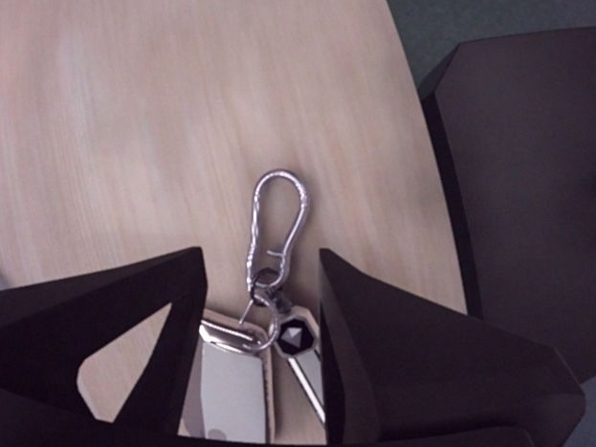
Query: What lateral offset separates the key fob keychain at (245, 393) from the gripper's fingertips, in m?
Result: 0.013m to the left to line up with the key fob keychain at (245, 393).
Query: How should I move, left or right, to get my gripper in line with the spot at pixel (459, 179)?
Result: It's right for the spot at pixel (459, 179).
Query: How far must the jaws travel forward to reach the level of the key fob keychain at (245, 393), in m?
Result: That'd be 0.007m.
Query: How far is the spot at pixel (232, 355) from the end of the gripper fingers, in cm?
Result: 5.3cm.
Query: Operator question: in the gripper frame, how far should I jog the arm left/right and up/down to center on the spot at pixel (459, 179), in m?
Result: To line the gripper up with the spot at pixel (459, 179) in its own frame, it should move 0.212m to the right and 0.100m down.
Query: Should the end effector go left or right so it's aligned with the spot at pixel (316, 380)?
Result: Right, as far as I can tell.
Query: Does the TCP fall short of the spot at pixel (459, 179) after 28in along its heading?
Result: No
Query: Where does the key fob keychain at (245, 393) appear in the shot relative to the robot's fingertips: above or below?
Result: In the shot, the key fob keychain at (245, 393) is below the robot's fingertips.
